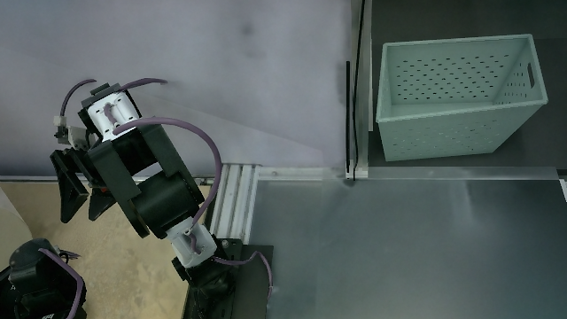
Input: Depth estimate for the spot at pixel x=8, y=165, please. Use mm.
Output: Somewhere near 1174mm.
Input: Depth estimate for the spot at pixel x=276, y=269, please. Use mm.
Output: Somewhere near 915mm.
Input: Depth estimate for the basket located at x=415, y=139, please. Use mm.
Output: Somewhere near 972mm.
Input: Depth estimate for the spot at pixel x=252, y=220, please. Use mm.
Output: Somewhere near 990mm.
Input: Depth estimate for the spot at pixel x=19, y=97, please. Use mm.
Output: Somewhere near 960mm.
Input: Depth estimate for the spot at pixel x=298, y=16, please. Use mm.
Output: Somewhere near 744mm.
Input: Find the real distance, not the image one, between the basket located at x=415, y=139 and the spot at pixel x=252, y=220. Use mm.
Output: approx 384mm
